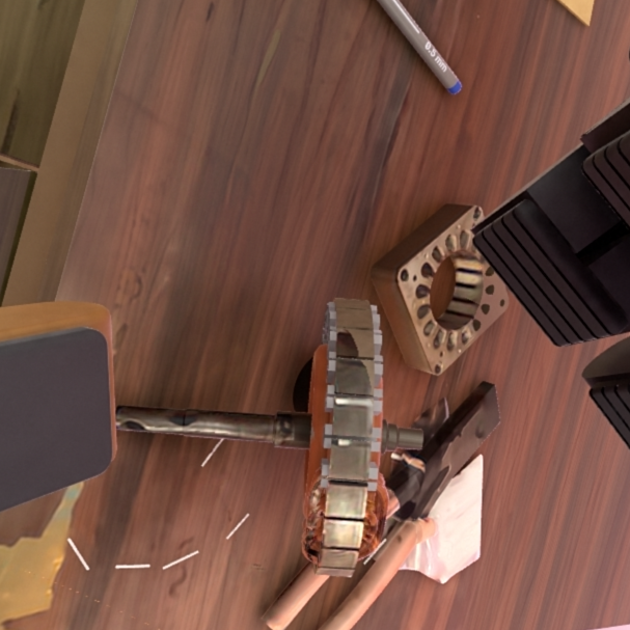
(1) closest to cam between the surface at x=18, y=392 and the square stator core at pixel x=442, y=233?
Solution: the surface at x=18, y=392
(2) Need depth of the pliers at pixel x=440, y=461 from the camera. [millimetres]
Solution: 467 mm
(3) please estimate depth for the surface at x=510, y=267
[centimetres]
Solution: 10.6 cm
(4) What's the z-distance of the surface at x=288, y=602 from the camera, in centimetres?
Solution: 40.6 cm
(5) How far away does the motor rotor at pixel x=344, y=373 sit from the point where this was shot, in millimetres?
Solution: 284 mm
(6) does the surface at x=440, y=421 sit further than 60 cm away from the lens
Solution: no
